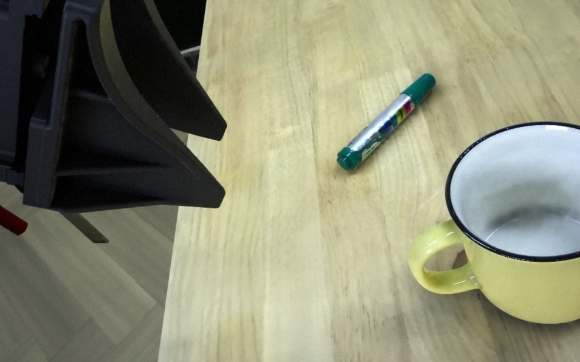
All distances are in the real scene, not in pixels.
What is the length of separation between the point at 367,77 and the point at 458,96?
98mm

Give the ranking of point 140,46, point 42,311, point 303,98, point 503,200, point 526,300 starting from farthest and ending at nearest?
point 42,311 > point 303,98 > point 503,200 > point 526,300 > point 140,46

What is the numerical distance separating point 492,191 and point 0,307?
1.608m

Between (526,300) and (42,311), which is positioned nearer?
(526,300)

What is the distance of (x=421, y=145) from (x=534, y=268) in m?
0.192

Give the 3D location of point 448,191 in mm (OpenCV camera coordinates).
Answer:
(90, 6, 315)

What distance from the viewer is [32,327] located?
1484mm

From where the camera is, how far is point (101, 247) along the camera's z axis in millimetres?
1593

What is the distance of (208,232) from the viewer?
1.592 feet

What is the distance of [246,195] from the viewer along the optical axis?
49.9cm

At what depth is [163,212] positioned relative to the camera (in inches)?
62.70

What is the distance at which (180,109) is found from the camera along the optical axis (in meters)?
0.288

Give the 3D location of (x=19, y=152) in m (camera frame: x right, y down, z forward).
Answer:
(-0.113, -0.012, 0.228)

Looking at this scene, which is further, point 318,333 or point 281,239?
point 281,239

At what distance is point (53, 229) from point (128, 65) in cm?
162.6

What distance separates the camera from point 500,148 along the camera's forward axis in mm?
333

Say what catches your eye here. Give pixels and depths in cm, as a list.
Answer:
- marker pen [374, 133]: 46.7 cm
- mug [522, 221]: 37.2 cm

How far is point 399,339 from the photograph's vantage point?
361 mm
